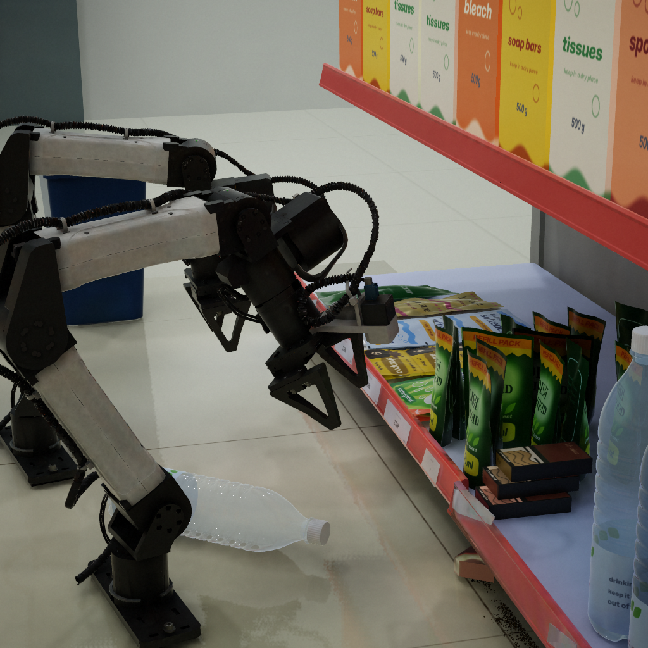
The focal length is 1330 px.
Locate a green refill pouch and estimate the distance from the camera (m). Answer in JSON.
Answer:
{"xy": [444, 355], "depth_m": 1.607}

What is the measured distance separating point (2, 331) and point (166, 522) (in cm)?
28.8

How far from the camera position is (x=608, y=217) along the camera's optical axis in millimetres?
1215

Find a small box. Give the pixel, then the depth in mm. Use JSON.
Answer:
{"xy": [548, 466], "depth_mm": 1454}

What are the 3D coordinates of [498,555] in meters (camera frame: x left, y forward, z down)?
(-0.180, 1.367, 0.238)

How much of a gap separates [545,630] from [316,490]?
573mm

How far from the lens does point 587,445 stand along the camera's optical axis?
1534 mm

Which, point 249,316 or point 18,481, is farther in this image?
point 18,481

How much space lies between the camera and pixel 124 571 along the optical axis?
1.442 metres

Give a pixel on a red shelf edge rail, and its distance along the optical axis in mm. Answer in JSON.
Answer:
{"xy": [454, 474], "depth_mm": 1533}

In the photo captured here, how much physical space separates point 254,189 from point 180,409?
44.0cm

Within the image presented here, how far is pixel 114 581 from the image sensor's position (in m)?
1.459

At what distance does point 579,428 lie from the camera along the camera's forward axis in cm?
150.7

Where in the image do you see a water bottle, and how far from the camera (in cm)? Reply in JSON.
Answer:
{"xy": [253, 519], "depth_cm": 156.8}

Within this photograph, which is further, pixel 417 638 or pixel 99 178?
pixel 99 178

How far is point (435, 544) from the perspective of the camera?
1622mm

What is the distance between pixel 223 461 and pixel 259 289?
1.634 ft

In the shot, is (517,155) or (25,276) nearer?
(25,276)

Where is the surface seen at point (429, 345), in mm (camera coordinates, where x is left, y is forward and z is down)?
(-157, 1972, 32)

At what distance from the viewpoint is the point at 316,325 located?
1.419m

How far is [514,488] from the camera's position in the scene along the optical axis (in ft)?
4.754
